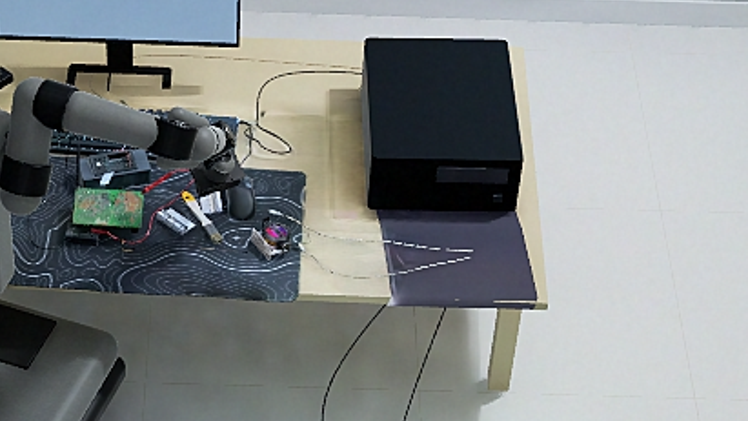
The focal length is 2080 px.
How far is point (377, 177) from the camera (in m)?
4.394
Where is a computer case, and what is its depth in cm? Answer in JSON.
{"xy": [437, 139], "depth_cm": 439.9}
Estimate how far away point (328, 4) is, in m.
5.479
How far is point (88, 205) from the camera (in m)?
4.406
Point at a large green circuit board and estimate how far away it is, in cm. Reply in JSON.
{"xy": [95, 203], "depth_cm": 441.1}
